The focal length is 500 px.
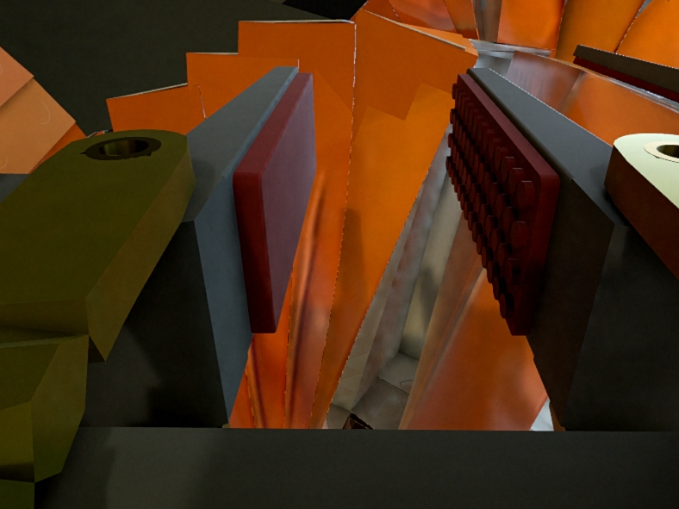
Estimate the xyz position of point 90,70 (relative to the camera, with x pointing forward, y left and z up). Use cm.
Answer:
(74.0, 36.4, 27.0)

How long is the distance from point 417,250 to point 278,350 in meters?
0.155

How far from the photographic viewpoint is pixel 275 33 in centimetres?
20.0

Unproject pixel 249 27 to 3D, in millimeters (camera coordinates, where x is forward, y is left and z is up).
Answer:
(202, 37, 93)

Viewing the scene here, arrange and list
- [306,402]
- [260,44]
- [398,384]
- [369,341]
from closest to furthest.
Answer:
[260,44] → [306,402] → [369,341] → [398,384]

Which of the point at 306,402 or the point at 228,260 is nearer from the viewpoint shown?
the point at 228,260

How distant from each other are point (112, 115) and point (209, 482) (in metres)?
0.247

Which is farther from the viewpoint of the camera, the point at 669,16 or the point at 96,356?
the point at 669,16

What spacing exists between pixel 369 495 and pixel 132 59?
0.861m

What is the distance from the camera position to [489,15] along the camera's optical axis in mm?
464

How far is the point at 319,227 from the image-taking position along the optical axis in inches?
8.69

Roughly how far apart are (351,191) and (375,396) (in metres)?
0.205

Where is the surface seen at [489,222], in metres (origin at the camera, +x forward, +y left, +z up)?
(0.069, -0.021, 0.004)

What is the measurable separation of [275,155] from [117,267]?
35mm

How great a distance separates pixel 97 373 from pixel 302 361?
0.197m

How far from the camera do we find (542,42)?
1.211 feet

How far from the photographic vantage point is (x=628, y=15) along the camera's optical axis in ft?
1.106

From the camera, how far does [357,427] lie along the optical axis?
1.184 ft

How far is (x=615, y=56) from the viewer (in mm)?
197

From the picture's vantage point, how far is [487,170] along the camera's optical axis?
0.238 ft

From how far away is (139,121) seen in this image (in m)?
0.231

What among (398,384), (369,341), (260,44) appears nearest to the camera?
(260,44)

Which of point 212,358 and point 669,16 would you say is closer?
point 212,358
